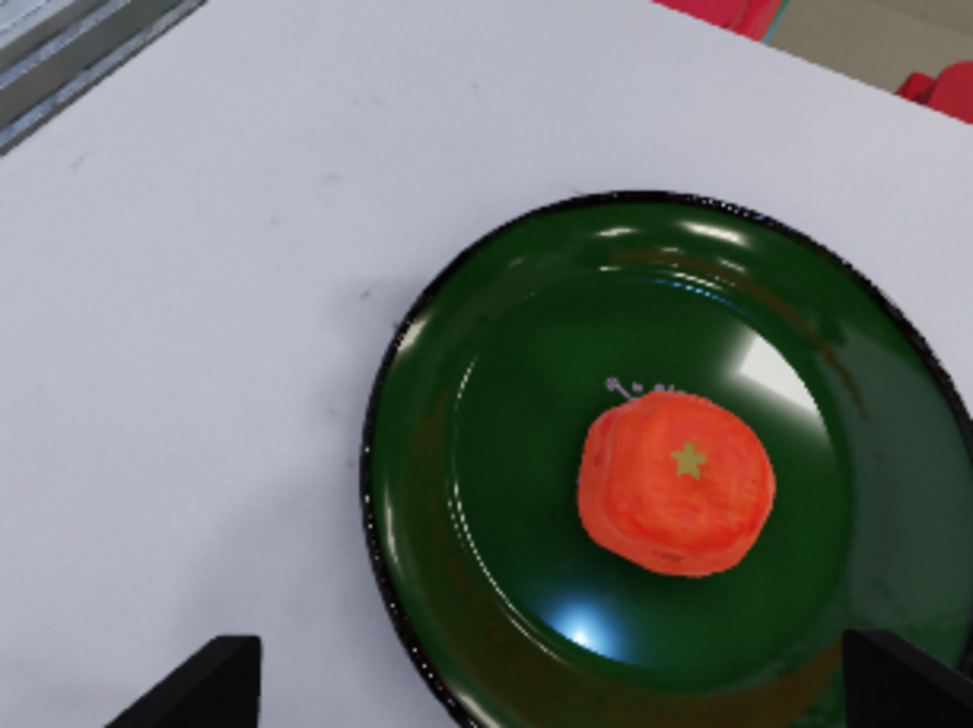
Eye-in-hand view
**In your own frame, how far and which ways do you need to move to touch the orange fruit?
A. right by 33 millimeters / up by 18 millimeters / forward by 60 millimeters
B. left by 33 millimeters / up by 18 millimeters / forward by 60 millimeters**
A.

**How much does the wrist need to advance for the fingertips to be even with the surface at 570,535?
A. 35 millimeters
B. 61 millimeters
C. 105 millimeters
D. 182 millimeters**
C.

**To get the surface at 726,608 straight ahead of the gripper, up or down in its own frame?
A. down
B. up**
A.

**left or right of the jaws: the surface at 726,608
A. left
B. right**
B.

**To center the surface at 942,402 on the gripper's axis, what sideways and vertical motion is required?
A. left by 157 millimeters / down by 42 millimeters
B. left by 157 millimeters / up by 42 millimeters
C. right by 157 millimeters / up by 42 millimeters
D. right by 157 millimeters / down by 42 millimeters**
C.

